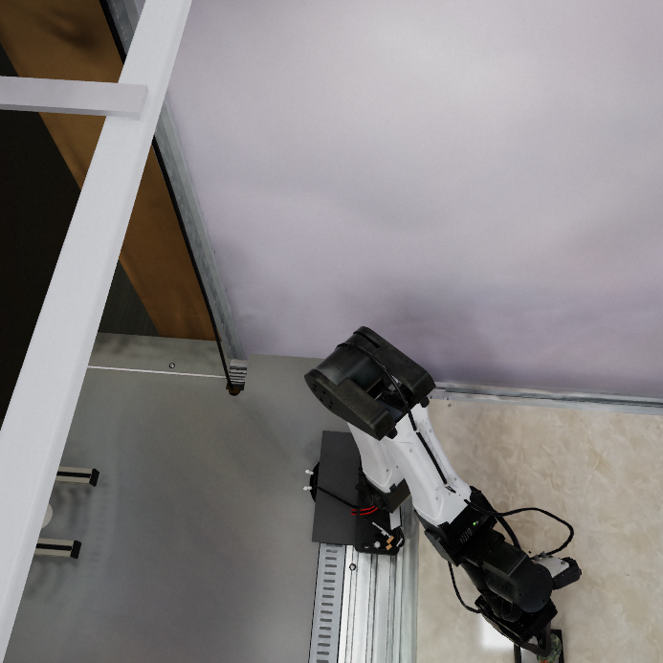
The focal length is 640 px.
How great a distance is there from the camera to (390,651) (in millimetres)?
955

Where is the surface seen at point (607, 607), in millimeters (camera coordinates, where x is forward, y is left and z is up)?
(970, -419, -420)

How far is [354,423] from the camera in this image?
716mm

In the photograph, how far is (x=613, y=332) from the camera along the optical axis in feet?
3.233

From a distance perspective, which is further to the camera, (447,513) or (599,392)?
(599,392)

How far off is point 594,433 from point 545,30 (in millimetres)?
759

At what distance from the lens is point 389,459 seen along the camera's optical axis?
0.849 metres

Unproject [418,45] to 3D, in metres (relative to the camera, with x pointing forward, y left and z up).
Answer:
(0.555, -0.076, 0.251)

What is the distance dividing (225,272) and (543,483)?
622 millimetres

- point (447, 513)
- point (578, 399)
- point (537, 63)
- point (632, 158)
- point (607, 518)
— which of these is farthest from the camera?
point (578, 399)

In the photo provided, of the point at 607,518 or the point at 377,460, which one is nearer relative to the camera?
the point at 377,460

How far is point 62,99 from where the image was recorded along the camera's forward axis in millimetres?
336

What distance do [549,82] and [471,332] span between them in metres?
0.501

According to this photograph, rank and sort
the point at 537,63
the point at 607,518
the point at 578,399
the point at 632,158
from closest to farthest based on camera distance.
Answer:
the point at 537,63 → the point at 632,158 → the point at 607,518 → the point at 578,399

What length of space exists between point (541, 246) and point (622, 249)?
100 millimetres

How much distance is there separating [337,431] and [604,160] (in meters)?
0.619

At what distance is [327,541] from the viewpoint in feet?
3.313

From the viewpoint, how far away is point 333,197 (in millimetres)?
750

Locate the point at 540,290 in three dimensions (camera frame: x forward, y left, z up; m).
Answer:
(0.894, -0.294, 0.058)

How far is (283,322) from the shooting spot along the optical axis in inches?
41.17

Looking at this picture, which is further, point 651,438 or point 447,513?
point 651,438

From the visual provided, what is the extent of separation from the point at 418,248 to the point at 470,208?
0.335 feet

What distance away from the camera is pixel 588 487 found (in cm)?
105.2
